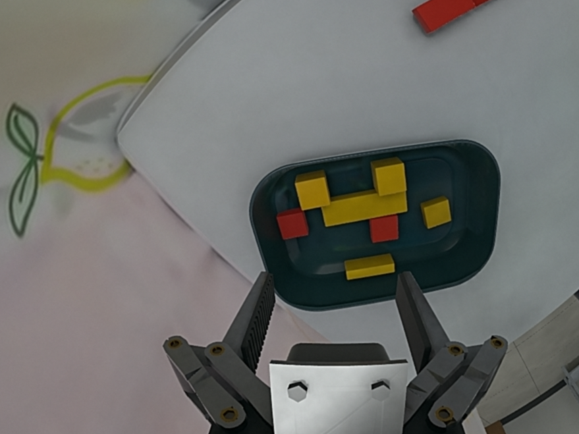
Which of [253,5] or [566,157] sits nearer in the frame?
[253,5]

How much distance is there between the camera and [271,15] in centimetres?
24.1

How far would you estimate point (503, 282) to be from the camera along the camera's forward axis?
354 mm

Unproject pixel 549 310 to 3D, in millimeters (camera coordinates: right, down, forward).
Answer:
(465, 183, 379)

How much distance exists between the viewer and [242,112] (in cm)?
28.6

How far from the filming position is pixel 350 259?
346mm

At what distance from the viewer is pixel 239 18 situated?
24.4 centimetres

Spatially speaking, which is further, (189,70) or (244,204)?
(244,204)

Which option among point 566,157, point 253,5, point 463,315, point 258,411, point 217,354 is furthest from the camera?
point 463,315

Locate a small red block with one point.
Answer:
[289, 220]

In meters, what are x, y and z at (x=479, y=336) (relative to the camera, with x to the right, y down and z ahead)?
(0.314, 0.209, 0.405)

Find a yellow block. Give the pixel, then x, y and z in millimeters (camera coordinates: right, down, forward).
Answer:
(363, 270), at (82, 61, 325)

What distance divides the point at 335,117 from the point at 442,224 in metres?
0.18

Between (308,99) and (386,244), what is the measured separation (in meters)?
0.19

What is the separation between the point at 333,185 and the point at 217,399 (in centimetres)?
25.2

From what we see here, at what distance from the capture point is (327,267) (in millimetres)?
351

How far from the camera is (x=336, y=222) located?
312 mm

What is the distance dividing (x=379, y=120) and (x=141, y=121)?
10.16 inches

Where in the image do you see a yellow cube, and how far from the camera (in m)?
(307, 184), 0.282 m

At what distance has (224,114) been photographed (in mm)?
288
